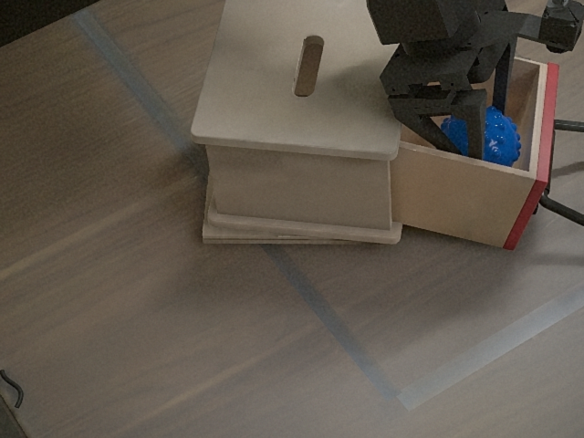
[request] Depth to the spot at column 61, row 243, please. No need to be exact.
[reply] 4 ft.
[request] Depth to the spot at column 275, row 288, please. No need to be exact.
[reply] 4 ft.
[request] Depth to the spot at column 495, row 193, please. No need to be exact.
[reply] 4 ft.
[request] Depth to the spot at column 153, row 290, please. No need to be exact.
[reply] 4 ft.
